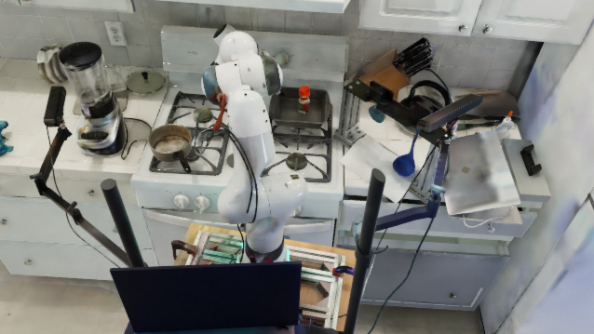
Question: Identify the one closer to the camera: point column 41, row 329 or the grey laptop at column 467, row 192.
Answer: grey laptop at column 467, row 192

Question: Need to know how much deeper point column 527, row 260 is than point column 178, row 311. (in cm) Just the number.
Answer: 80

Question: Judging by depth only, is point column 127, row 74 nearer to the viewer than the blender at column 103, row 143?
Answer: no

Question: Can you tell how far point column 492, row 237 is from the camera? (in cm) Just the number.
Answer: 205

